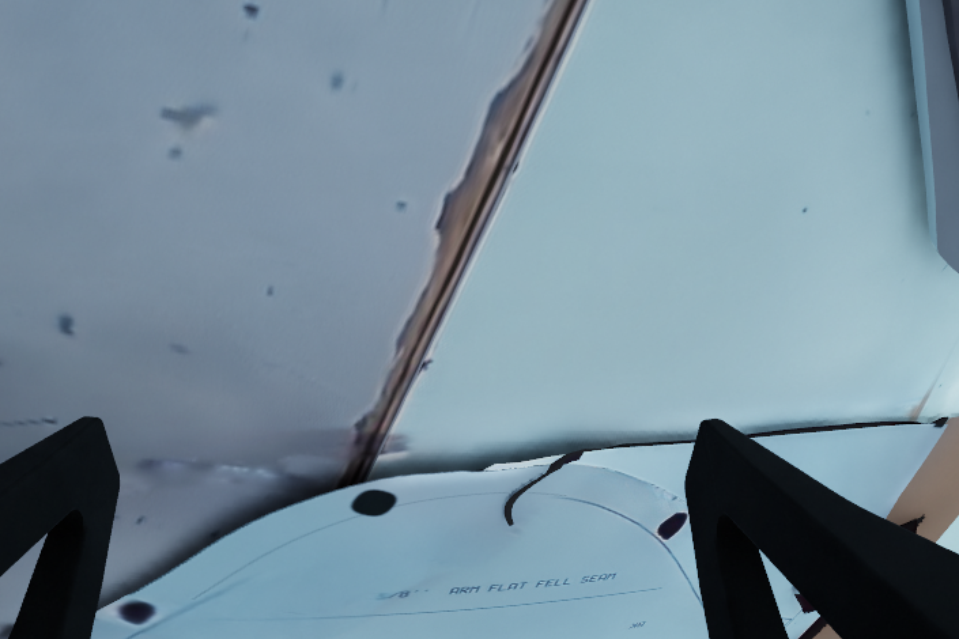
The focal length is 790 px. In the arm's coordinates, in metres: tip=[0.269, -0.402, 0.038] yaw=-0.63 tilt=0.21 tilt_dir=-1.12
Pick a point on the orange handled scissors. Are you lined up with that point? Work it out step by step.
Orange handled scissors: at (956, 45)
Where the gripper would land: (338, 170)
Offset right in the image ≈ 0.166 m
Offset up in the image ≈ 0.037 m
Image right, in the arm's axes = (cos(yaw), sin(yaw)) = (cos(-0.63), sin(-0.63)) = (0.808, -0.589)
Image up, in the arm's axes = (-sin(yaw), cos(yaw)) = (0.589, 0.808)
Move = offset right · image right + offset up · image up = 0.166 · (0.808, -0.589) + 0.037 · (0.589, 0.808) = (0.156, -0.068) m
New position = tip + move = (0.269, -0.402) + (0.156, -0.068) = (0.425, -0.470) m
Length of the move = √(0.156² + (-0.068)²) = 0.170 m
Lined up (within 0.02 m)? 0.170 ≥ 0.02, so no
